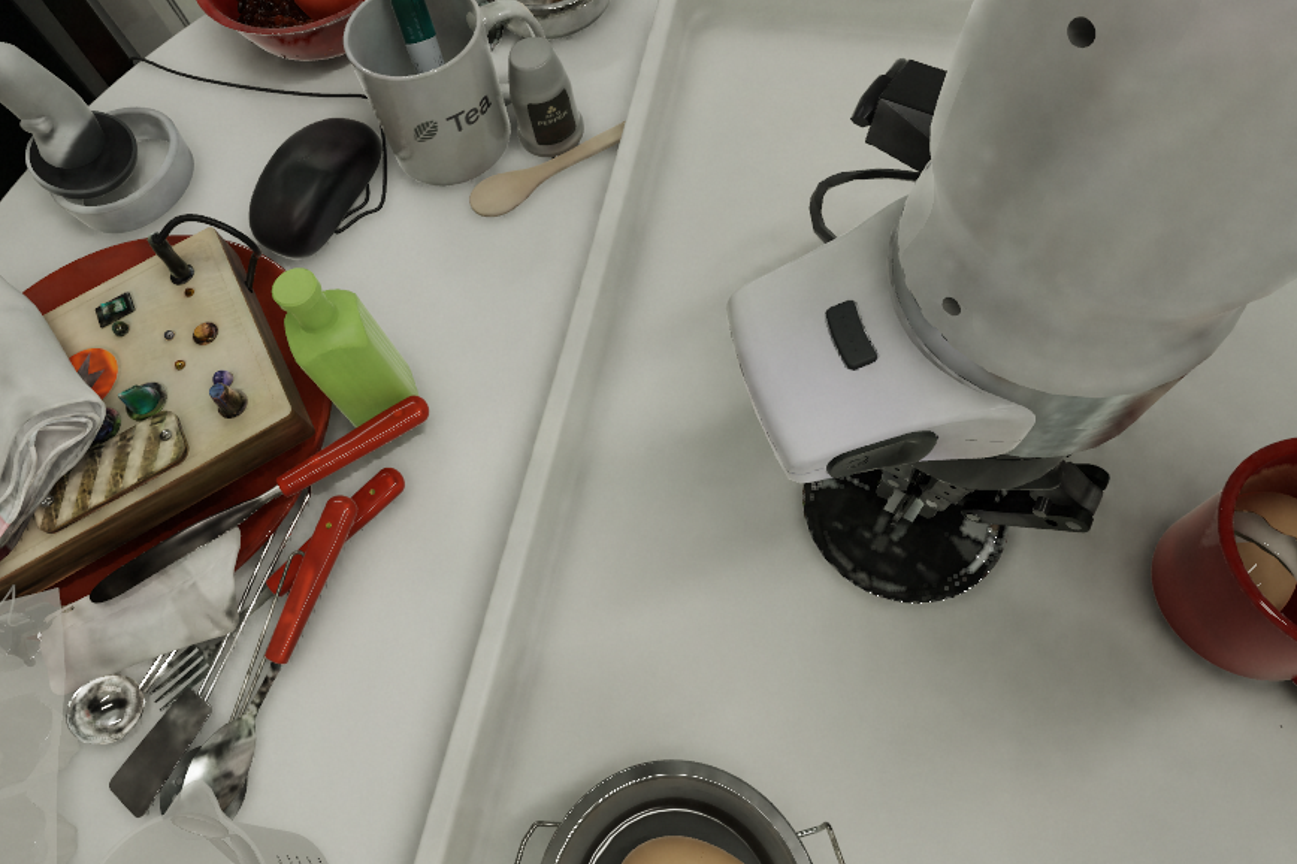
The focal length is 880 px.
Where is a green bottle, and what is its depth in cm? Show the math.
Position in the image: (366, 384)
Opposite edges: (303, 369), (373, 317)
Apparent size = sqrt((373 - 303)**2 + (369 - 317)**2) = 87 px
Actual size ~ 4.8 cm
Distance from the camera = focal length * actual size / apparent size = 880 * 4.8 / 87 = 48.6 cm
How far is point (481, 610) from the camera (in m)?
0.456
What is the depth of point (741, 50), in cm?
59.8
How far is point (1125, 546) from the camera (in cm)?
42.4
